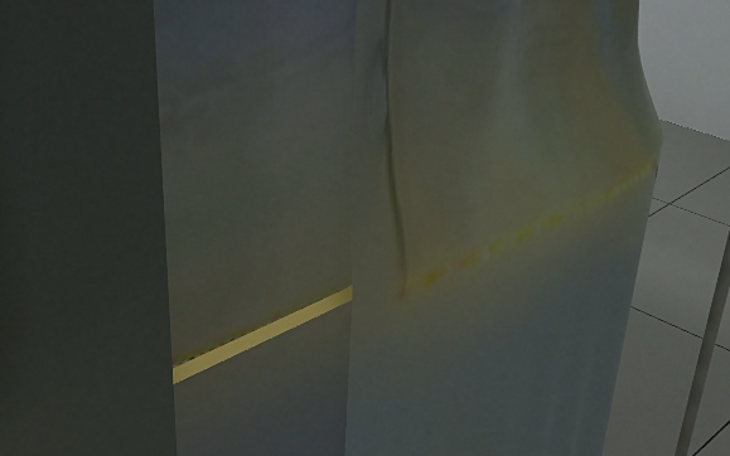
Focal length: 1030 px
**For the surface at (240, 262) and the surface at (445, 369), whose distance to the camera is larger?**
the surface at (445, 369)

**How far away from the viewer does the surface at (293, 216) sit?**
about 41.5 inches

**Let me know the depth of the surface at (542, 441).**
about 63.4 inches

